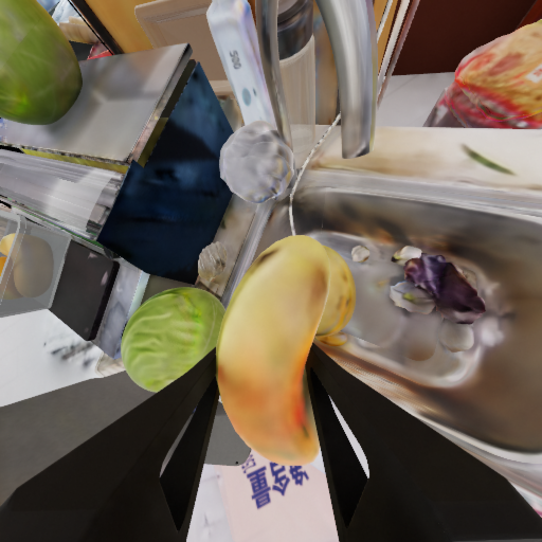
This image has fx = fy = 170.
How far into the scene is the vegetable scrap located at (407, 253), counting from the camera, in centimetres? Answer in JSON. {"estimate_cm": 38.5}
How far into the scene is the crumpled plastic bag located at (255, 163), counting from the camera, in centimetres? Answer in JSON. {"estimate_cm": 24.6}
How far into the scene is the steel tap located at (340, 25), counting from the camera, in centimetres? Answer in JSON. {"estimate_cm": 7.4}
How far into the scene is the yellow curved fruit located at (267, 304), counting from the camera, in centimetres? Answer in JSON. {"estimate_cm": 6.9}
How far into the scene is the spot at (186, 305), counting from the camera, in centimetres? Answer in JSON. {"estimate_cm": 21.3}
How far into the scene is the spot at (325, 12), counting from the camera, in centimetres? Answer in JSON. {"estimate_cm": 7.5}
